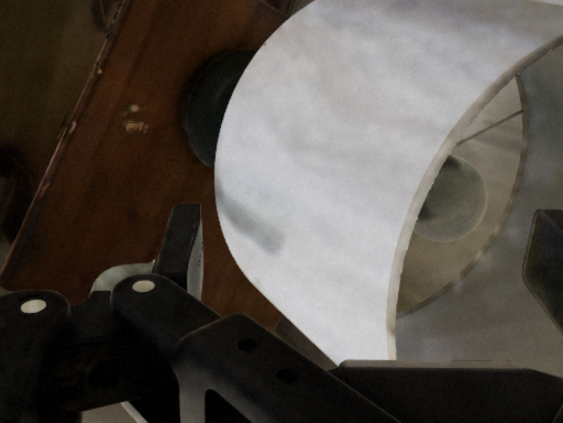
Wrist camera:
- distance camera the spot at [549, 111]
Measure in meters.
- Seen from the camera, the spot at [549, 111] lies at a depth of 0.504 meters.
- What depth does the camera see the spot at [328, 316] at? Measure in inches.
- The spot at [328, 316] is at a depth of 13.2 inches.
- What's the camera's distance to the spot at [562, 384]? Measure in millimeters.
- The spot at [562, 384] has a depth from the camera of 97 millimeters.
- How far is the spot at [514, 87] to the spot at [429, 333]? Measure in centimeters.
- As the crow flies, the spot at [514, 87] to the spot at [429, 333] is 38.9 centimeters.
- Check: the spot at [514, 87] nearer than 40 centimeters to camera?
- no
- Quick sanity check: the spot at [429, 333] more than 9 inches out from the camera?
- yes
